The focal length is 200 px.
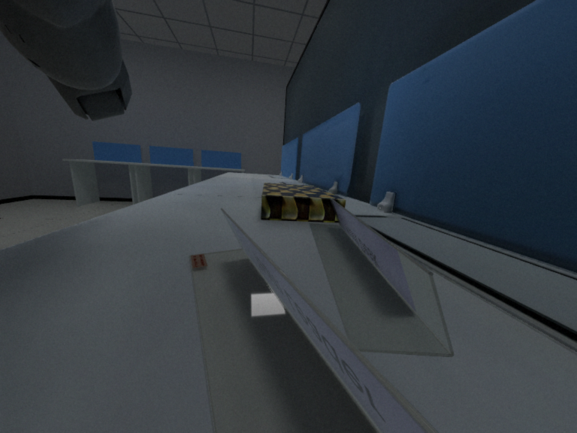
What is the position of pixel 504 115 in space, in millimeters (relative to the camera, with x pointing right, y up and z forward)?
(304, 142, 288)

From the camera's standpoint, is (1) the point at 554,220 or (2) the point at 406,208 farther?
(2) the point at 406,208

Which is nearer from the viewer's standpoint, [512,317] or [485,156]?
[512,317]

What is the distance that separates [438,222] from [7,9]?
584 mm

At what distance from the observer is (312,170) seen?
45.21 inches

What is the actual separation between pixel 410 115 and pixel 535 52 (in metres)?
0.20

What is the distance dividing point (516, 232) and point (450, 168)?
0.466ft

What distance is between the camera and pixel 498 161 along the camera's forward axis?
294mm

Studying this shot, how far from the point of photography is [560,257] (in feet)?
0.77

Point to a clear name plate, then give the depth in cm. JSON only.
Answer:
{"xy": [410, 322], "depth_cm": 13.0}

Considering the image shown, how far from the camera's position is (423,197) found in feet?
1.38

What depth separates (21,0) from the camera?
0.15 m

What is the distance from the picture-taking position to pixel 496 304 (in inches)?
6.07

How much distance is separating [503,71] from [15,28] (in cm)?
56.0

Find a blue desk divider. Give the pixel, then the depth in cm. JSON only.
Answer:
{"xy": [327, 158], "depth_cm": 93.2}

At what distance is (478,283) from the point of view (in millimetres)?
187

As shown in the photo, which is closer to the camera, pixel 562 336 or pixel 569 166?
pixel 562 336

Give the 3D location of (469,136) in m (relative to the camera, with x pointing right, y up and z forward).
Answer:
(0.295, 0.131, 0.334)

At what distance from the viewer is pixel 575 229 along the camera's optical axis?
223 mm
